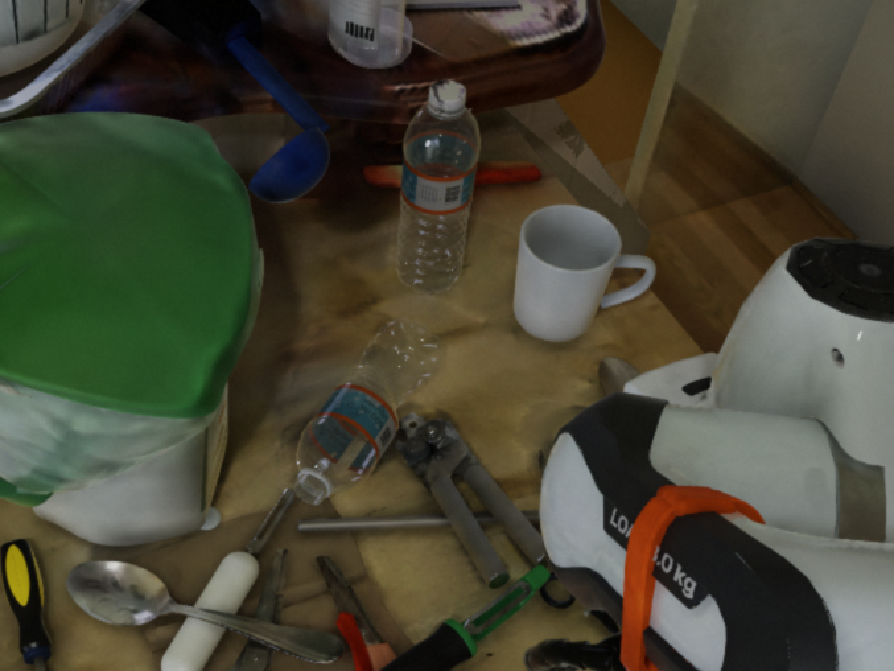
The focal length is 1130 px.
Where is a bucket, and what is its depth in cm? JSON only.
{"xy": [90, 283], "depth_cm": 70.6}
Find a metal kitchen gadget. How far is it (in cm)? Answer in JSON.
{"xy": [437, 453], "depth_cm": 89.6}
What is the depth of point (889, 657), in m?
0.300
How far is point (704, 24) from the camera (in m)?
2.016
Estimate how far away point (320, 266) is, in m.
1.050
